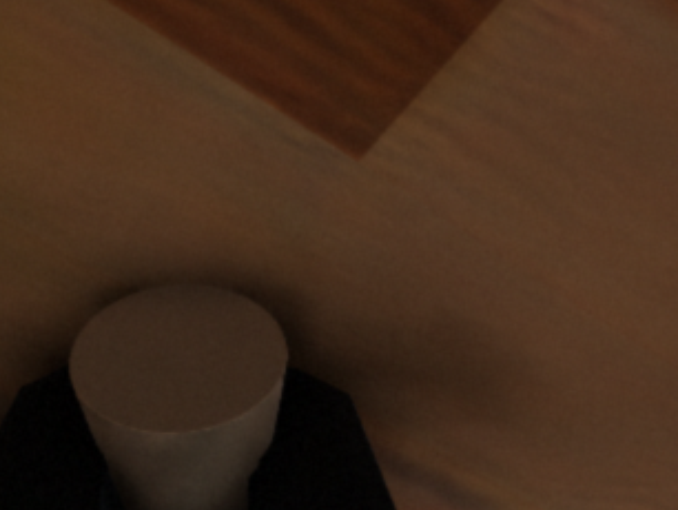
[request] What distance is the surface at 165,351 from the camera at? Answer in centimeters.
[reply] The range from the camera to the surface at 165,351 is 12.8 centimetres.
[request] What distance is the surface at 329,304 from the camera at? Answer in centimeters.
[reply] The range from the camera to the surface at 329,304 is 14.1 centimetres.
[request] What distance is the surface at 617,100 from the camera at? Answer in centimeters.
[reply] The range from the camera to the surface at 617,100 is 12.7 centimetres.
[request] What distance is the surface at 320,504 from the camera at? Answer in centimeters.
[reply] The range from the camera to the surface at 320,504 is 12.5 centimetres.
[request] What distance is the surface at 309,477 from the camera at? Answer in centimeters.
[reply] The range from the camera to the surface at 309,477 is 12.8 centimetres.
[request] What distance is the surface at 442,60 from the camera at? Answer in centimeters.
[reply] The range from the camera to the surface at 442,60 is 12.3 centimetres.
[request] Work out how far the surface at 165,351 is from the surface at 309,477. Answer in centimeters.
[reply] The distance of the surface at 165,351 from the surface at 309,477 is about 2.1 centimetres.
